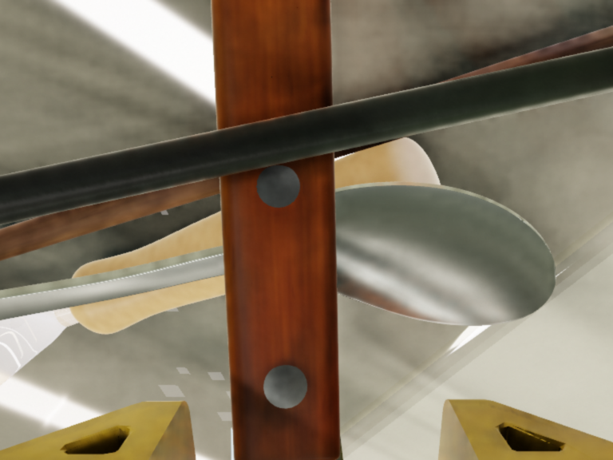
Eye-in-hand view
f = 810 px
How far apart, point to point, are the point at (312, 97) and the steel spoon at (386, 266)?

5.4 cm

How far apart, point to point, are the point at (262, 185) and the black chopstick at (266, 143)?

1.0 cm

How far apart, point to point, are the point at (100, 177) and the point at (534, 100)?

5.8 cm

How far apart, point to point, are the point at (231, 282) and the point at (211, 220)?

5.6 cm

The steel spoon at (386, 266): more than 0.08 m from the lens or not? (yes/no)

yes

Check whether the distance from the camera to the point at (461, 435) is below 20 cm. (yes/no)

yes

